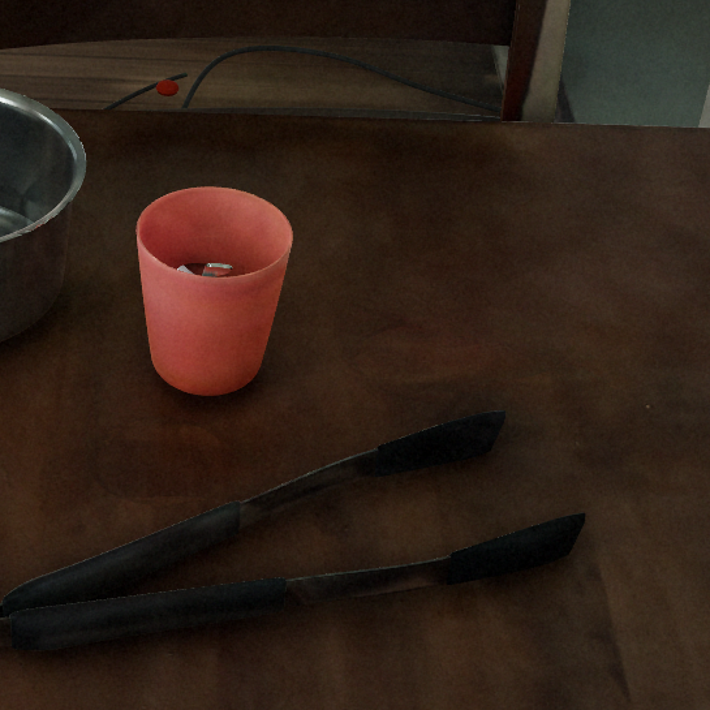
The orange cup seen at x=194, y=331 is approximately 67 mm in width.
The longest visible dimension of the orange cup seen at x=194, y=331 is 104 mm.
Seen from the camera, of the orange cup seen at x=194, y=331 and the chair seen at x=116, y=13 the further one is the chair.
